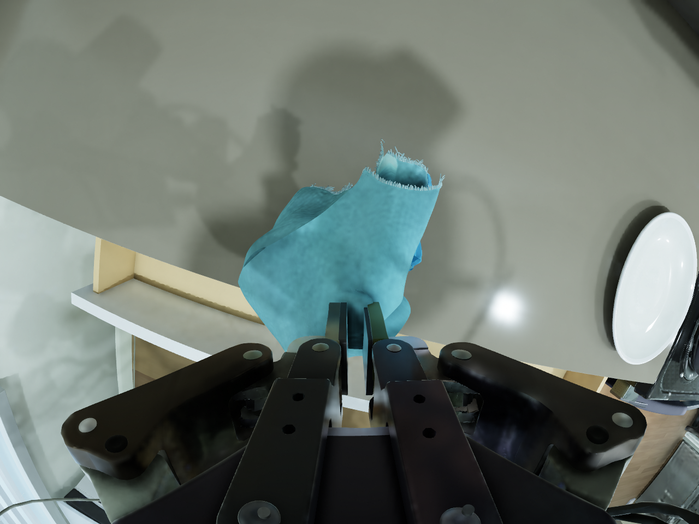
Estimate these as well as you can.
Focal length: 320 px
Does the white plate at (x=641, y=335) lie beyond 70cm of the camera? True or false?
Answer: false
Does the blue towel at (x=390, y=204) lie beyond 33cm of the camera? True or false?
Answer: false
Does the surface at (x=205, y=425) lie beyond 4cm of the camera? True or false?
Answer: true
Does the surface at (x=360, y=82) lie beyond 20cm of the camera? True or false?
Answer: true
